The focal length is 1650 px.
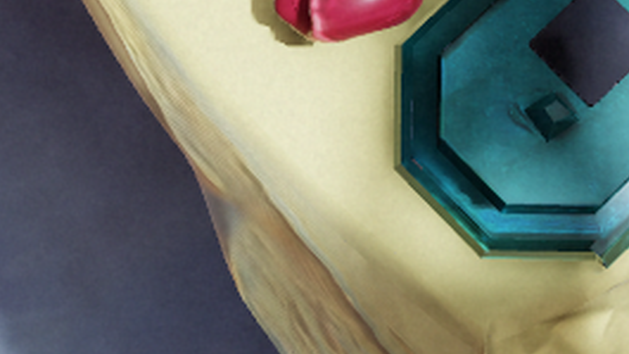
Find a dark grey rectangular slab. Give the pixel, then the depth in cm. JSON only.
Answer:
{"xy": [592, 29], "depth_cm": 73.8}

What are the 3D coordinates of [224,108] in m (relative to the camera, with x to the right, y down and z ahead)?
(-0.043, -0.033, 0.794)

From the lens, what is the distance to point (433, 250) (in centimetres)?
78.2

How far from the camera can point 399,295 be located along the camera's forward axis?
0.79 metres

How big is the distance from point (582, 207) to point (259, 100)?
15.9 centimetres

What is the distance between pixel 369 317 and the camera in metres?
0.80

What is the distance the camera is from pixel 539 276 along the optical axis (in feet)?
2.55

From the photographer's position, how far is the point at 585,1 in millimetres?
740

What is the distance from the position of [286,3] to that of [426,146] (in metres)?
0.09

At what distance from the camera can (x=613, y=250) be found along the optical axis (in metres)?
0.77

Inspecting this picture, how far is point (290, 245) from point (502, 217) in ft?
0.37

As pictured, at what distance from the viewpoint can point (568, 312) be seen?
2.576ft

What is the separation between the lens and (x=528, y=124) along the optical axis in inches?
29.08

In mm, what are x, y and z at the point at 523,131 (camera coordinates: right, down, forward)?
(92, -20, 738)

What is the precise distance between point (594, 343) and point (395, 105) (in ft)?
0.49
